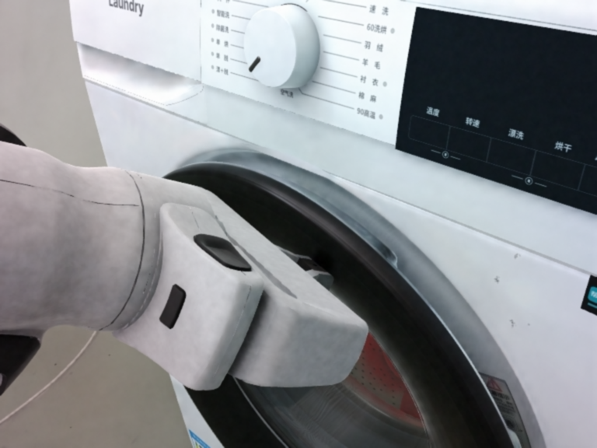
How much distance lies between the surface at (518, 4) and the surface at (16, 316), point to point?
28.9cm or so.
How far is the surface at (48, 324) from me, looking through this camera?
31.5cm from the camera.
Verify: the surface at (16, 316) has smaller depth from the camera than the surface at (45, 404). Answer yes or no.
yes
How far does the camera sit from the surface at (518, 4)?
I'd estimate 32.3cm.
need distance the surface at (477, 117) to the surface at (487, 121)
I'd say 0.6cm.
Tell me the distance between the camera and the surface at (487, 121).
It's 34.9cm away.
